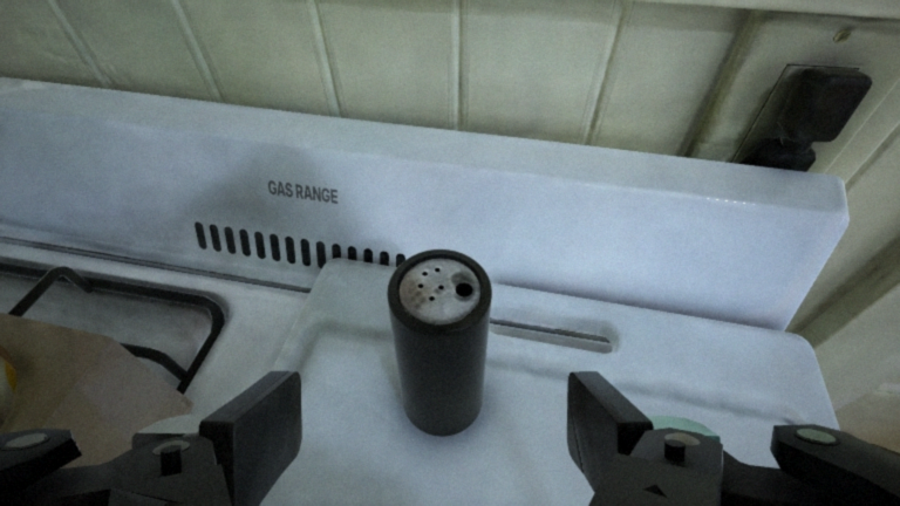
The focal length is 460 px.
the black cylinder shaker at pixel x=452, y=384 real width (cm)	3.6
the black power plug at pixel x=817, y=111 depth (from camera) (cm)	22.7
